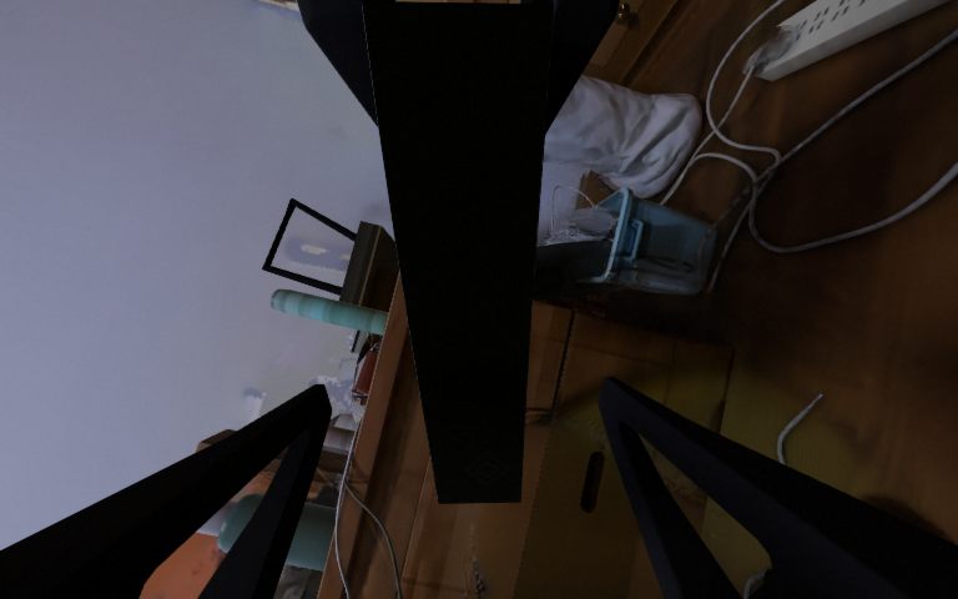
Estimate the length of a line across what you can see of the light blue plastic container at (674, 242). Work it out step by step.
True size: about 13.7 cm
Opposite edges: (620, 284), (634, 196)
Size in the image = sqrt((634 - 620)^2 + (284 - 196)^2) = 89 px
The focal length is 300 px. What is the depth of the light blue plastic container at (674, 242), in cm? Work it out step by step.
Distance from the camera = focal length * true size / size in the image = 300 * 13.7 / 89 = 46.2 cm
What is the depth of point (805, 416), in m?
0.316
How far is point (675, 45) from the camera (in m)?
0.688
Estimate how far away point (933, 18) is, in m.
0.290
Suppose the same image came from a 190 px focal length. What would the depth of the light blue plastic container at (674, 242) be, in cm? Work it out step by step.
Distance from the camera = focal length * true size / size in the image = 190 * 13.7 / 89 = 29.2 cm
